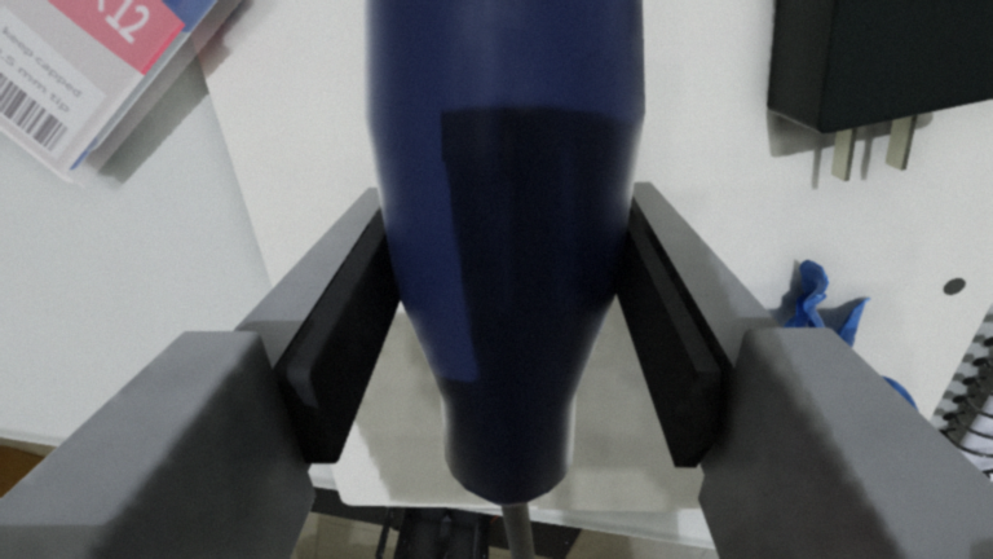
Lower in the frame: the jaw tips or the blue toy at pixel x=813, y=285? The blue toy at pixel x=813, y=285
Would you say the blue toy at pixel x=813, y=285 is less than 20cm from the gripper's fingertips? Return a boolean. True
